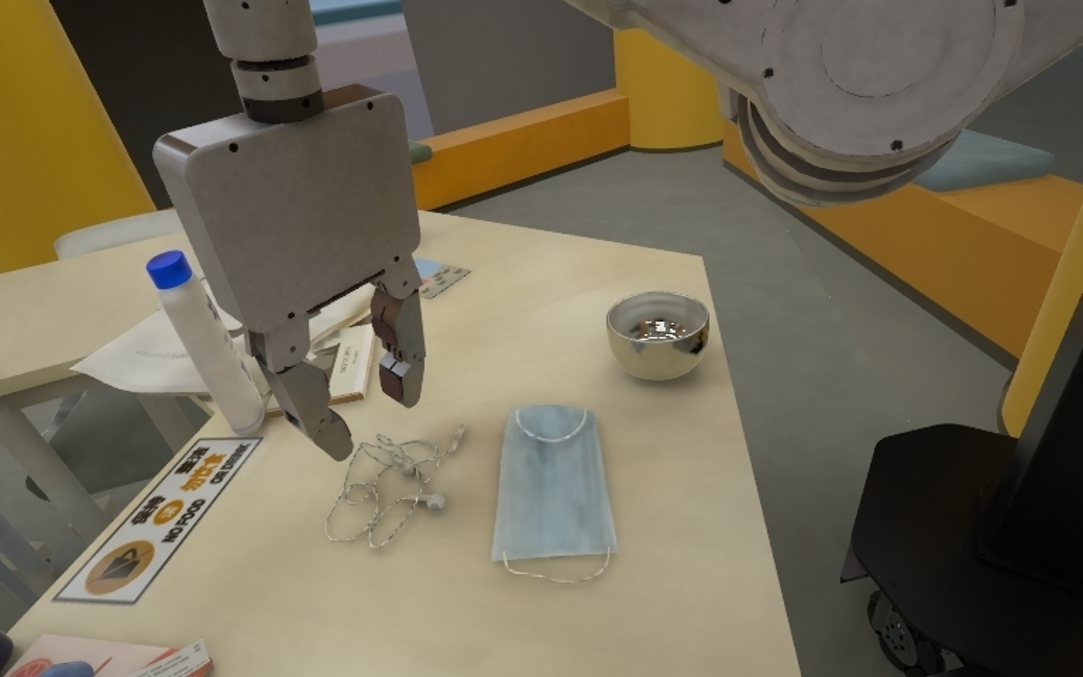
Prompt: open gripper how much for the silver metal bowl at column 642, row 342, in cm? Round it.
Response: 10

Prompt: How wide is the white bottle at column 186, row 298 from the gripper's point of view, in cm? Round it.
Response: 5

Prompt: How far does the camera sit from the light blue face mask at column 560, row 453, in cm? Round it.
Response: 53

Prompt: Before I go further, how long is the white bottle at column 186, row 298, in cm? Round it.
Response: 18

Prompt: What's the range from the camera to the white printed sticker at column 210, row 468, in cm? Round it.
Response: 59

